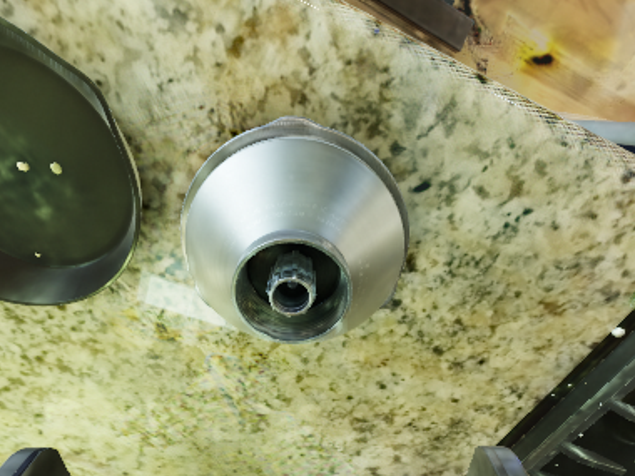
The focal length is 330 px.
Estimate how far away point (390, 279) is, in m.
0.19
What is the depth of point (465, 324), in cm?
26.3
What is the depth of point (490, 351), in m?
0.28
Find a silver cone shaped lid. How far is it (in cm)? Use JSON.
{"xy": [263, 211], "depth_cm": 15.2}
